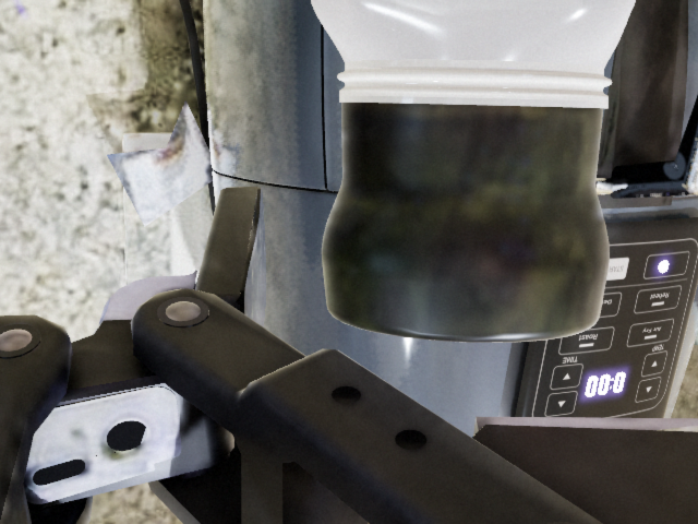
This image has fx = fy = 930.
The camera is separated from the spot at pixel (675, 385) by 476 millimetres.
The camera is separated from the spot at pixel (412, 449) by 82 millimetres.
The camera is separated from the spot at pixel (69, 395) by 105 millimetres.
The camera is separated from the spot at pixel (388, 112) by 150 millimetres.
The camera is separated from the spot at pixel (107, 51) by 572 millimetres.
